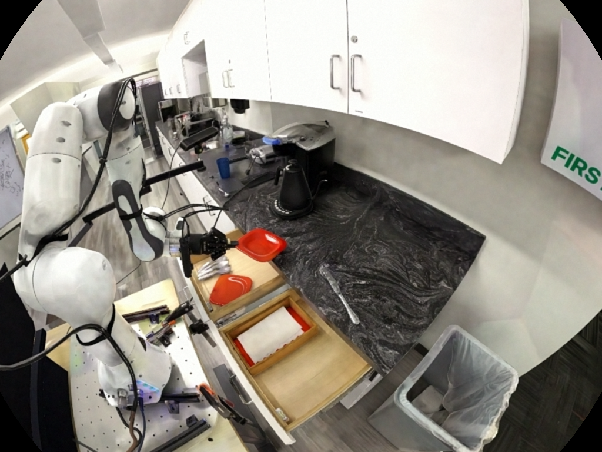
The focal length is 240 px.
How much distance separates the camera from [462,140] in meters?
0.41

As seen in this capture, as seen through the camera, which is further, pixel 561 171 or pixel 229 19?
pixel 229 19

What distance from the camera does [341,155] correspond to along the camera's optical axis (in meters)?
1.19

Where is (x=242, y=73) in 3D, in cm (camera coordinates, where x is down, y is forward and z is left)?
(-79.2, 103.3, 30.5)

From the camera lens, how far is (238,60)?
1.01 metres

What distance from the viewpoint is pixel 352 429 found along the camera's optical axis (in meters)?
0.93

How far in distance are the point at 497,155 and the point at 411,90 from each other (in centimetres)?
24.5

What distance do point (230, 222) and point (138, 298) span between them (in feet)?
2.02

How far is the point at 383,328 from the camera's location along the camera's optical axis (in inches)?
22.99

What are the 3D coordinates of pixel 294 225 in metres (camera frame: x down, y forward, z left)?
(-0.001, 0.969, 0.028)

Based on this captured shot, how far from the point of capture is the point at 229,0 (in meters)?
0.81

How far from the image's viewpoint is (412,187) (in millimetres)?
917

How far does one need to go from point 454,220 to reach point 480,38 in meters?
0.68

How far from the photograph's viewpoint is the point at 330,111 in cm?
111.4

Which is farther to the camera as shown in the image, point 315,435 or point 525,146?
point 315,435

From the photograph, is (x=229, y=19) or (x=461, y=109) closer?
(x=461, y=109)

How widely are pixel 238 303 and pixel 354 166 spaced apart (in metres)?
0.84
